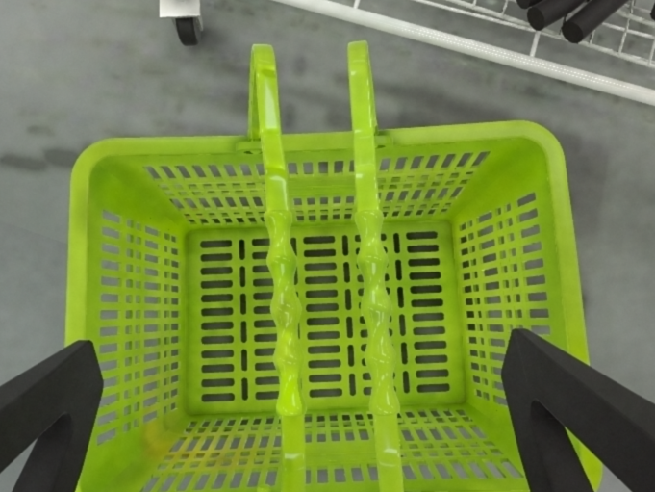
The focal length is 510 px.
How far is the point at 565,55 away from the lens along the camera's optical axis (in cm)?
56.7

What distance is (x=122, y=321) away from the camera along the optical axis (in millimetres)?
390

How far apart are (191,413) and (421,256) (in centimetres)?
27.7

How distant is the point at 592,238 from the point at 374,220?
425 millimetres

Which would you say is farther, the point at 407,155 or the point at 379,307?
the point at 407,155

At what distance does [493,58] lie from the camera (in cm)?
45.0

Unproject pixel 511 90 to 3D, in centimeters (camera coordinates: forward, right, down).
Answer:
(56.1, 20.1, -17.0)

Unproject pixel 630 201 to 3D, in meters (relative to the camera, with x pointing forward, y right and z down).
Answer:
(0.546, 0.320, -0.047)

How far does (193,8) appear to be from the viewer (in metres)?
0.504

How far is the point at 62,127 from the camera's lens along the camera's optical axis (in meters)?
0.546

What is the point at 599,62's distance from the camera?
0.567m

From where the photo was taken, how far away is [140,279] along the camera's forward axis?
1.391 feet

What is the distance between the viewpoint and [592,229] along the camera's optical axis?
21.32 inches

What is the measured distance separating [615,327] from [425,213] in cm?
22.6

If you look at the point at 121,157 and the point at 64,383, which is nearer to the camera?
the point at 64,383

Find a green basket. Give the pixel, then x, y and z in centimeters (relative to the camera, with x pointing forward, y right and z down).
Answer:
(93, 192), at (35.8, -16.6, -3.8)

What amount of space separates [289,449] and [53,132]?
19.45 inches

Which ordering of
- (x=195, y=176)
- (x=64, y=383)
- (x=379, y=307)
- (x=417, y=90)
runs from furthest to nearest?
(x=417, y=90) > (x=195, y=176) > (x=379, y=307) > (x=64, y=383)
